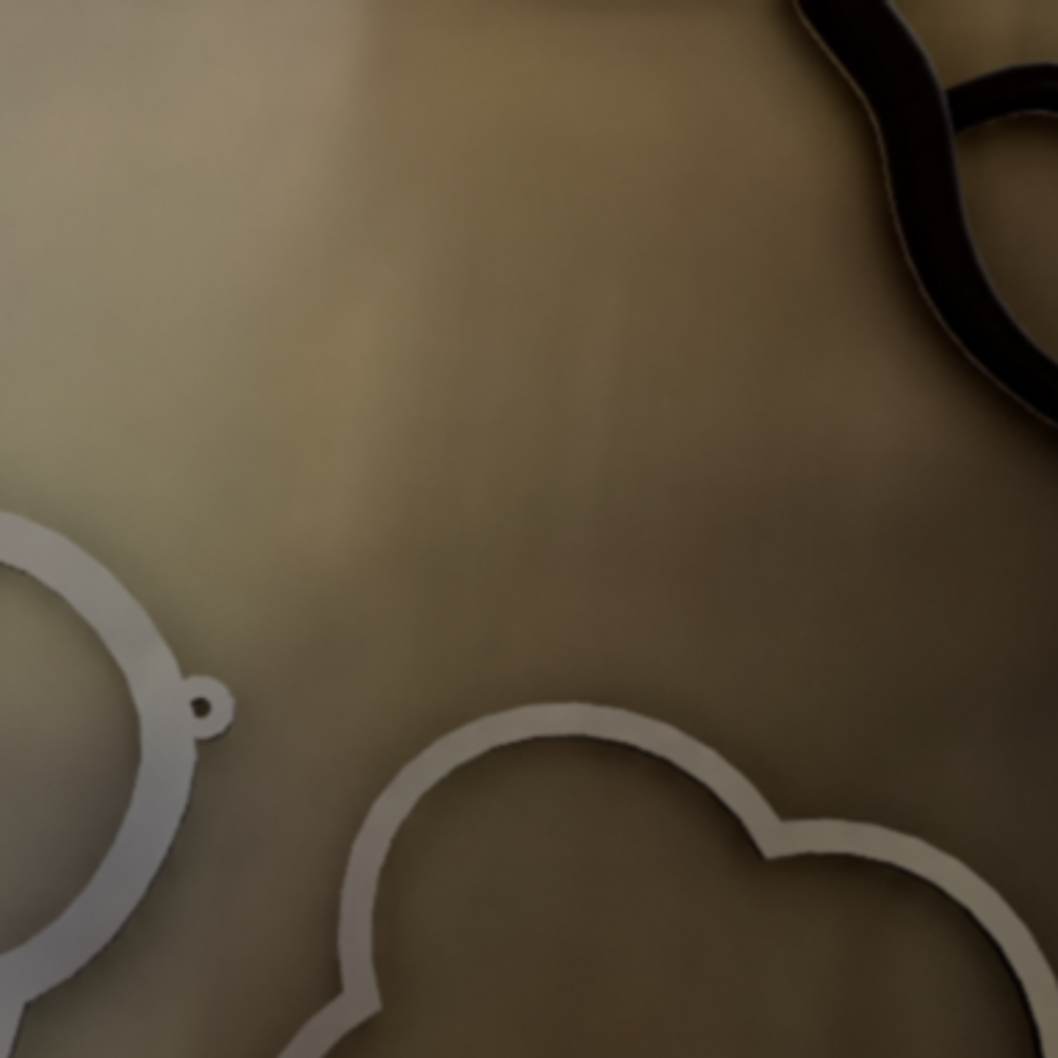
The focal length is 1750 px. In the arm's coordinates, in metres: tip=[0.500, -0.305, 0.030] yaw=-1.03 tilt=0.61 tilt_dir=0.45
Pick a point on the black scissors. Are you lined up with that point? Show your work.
Black scissors: at (926, 231)
Where the gripper would land if lowered vertically: (400, 883)
Error right in the image ≈ 0.055 m
Error up in the image ≈ 0.067 m
Image right, in the arm's axes = (cos(yaw), sin(yaw)) = (cos(-1.03), sin(-1.03)) = (0.515, -0.857)
Image up, in the arm's axes = (-sin(yaw), cos(yaw)) = (0.857, 0.515)
Move = error right × image right + error up × image up = 0.055 × (0.515, -0.857) + 0.067 × (0.857, 0.515) = (0.086, -0.013) m
Goal = tip + move = (0.500, -0.305) + (0.086, -0.013) = (0.586, -0.318) m
Length of the move = √(0.086² + (-0.013)²) = 0.087 m
Lined up (within 0.02 m)? 0.087 ≥ 0.02, so no
